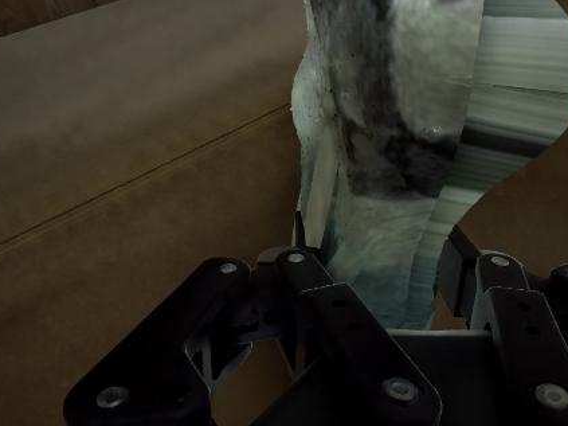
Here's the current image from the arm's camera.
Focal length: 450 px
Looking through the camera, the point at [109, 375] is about 0.08 metres away.
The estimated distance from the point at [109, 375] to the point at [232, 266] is 0.04 metres.
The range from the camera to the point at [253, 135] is 0.18 metres.
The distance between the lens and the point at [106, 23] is 0.49 metres.
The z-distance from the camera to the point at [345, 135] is 0.11 metres.
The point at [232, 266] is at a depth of 0.12 metres.
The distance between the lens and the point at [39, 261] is 0.15 metres.
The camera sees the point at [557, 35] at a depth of 0.11 metres.
